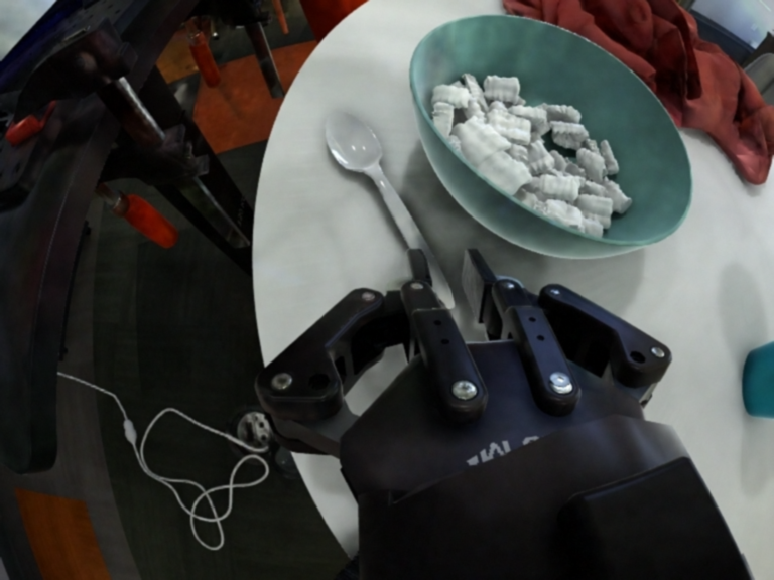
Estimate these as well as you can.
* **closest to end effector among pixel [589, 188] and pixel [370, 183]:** pixel [370, 183]
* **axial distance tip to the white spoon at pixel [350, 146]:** 7.0cm
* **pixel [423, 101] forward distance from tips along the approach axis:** 5.2cm
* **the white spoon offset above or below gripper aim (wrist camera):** 5.1cm up
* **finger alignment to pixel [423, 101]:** 0.5cm to the left, 8.0cm up
